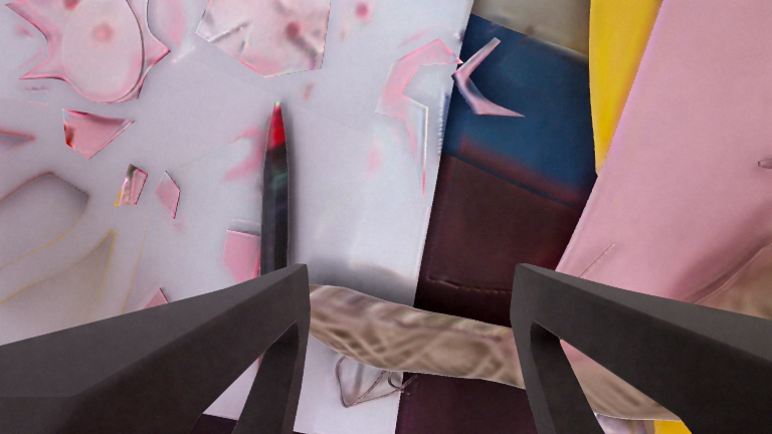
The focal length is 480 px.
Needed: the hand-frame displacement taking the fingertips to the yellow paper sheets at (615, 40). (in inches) Right 3.3 inches, then up 1.9 inches, then forward 4.1 inches.
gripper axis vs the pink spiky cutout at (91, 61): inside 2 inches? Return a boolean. False
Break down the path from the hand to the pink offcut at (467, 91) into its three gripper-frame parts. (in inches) Right 1.2 inches, then up 1.0 inches, then forward 4.8 inches.
